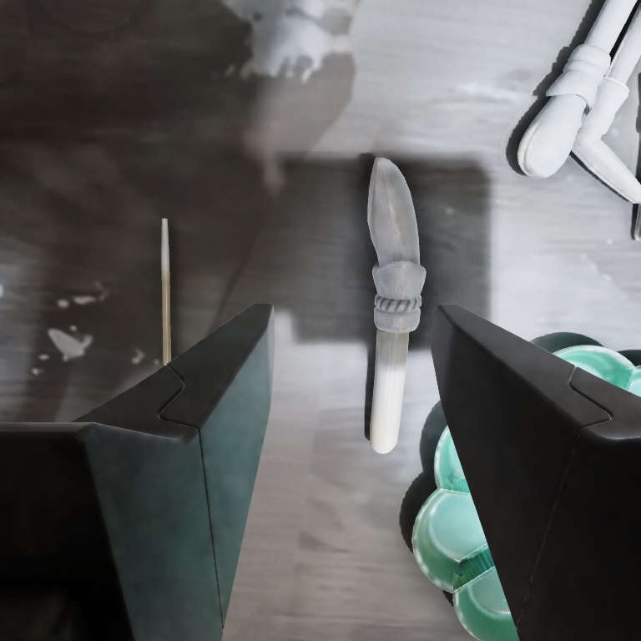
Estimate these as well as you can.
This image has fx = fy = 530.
**What left-right shift would put the TCP in line with the thin wooden skewer located at (165, 234)?
1) 6 cm to the right
2) 6 cm to the left**
2

**How far away from the fingertips is the surface at (386, 365)?
1) 13 cm
2) 4 cm
3) 7 cm**
3

**I want to know the distance between the gripper fingertips and the surface at (245, 104).
1) 15 cm
2) 10 cm
3) 7 cm**
2

**How far ahead of the fingertips, along the gripper's axis, is the thin wooden skewer located at (165, 234)?
1) 7 cm
2) 4 cm**
1

